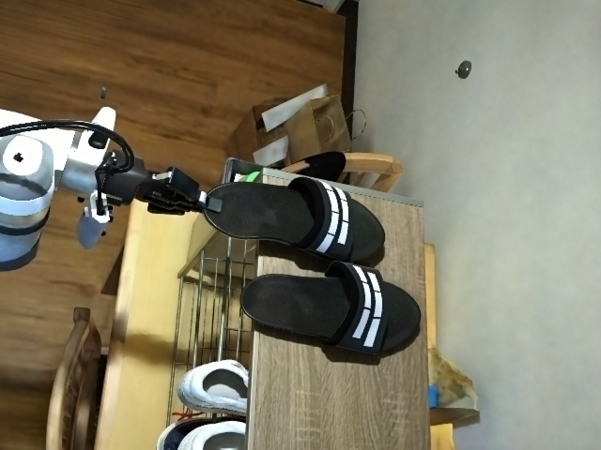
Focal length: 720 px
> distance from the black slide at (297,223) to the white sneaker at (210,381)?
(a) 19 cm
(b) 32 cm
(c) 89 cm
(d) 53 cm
b
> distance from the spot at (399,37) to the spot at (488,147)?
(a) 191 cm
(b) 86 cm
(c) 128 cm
b
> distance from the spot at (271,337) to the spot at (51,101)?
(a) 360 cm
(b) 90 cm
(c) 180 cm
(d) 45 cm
c
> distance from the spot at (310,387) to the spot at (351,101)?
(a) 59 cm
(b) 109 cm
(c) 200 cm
c
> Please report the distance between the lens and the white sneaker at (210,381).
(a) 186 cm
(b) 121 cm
b
